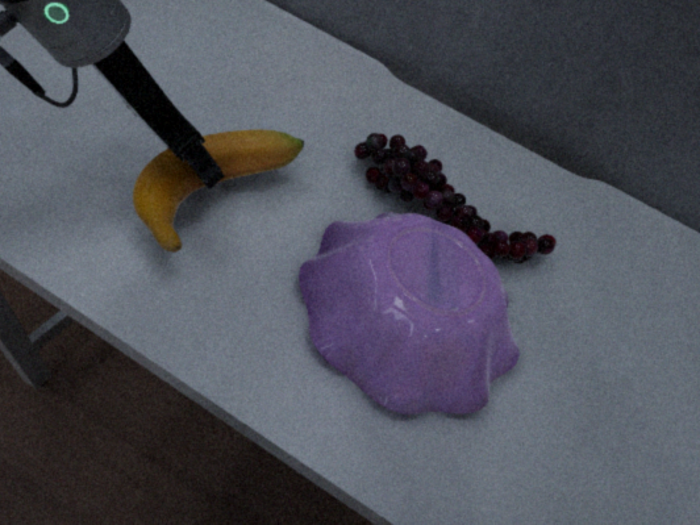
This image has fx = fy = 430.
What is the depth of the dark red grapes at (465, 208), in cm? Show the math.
Physical size ≈ 23.2 cm
Endpoints: (360, 143), (536, 252)
Apparent size = √((536 - 360)² + (252 - 143)²) = 207 px
Depth = focal length × physical size / apparent size = 430 × 23.2 / 207 = 48.2 cm
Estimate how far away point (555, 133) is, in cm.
65.9
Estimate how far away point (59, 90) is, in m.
0.47
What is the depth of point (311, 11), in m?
0.72
